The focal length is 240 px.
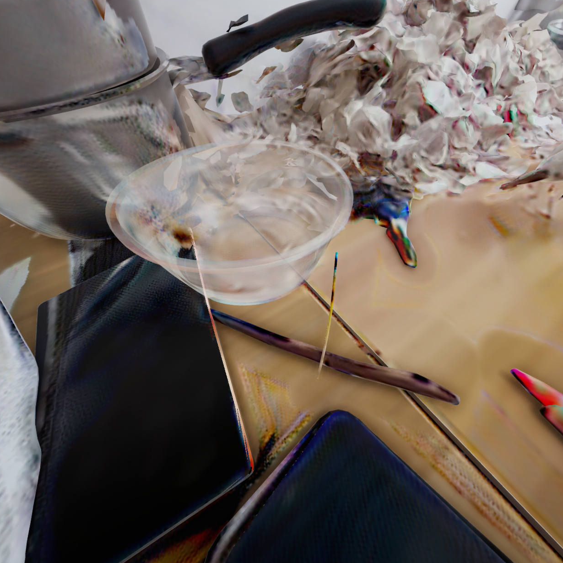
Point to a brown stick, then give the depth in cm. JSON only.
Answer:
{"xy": [379, 376], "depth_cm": 10.9}

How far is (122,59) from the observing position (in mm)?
115

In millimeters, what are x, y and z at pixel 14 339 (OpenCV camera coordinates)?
(-126, 27, 111)

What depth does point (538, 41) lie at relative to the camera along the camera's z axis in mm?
342

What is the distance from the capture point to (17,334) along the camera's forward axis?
112 mm

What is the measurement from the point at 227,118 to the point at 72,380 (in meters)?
0.272

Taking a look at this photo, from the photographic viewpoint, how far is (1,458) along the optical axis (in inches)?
3.49

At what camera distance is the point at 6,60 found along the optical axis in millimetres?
91

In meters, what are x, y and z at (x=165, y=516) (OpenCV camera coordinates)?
(-0.042, 0.085, 0.086)

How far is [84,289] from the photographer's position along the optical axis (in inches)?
5.73

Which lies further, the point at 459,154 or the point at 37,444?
the point at 459,154

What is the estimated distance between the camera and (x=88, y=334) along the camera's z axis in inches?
5.04

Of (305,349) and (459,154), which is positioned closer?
(305,349)

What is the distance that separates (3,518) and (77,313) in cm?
8.6

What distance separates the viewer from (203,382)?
0.368 ft

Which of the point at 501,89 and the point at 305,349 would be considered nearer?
the point at 305,349

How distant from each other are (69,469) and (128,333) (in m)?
0.057

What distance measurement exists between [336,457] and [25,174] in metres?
0.198

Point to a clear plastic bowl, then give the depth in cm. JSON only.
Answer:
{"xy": [263, 220], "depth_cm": 18.6}
